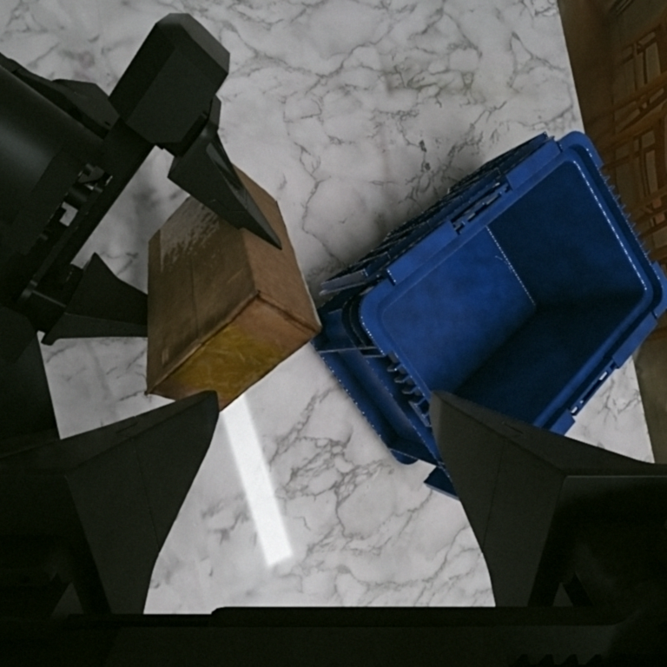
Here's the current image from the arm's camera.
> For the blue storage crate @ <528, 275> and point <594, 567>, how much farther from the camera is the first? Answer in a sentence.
Behind point <594, 567>, at a greater camera distance, sits the blue storage crate @ <528, 275>, by 45.3cm.
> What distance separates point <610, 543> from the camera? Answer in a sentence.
Point <610, 543> is at a depth of 7.5cm.
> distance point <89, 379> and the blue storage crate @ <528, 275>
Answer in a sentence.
Taking depth into account, point <89, 379> and the blue storage crate @ <528, 275> are 49.0cm apart.
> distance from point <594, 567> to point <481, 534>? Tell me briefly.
Straight-line distance, point <594, 567> to point <481, 534>: 4.1cm.
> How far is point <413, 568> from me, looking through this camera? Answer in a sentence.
Measured from the camera, point <413, 568> is 46.6cm away.
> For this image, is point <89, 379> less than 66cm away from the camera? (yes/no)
yes
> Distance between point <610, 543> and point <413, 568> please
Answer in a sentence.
The distance of point <610, 543> from point <413, 568> is about 45.0cm.
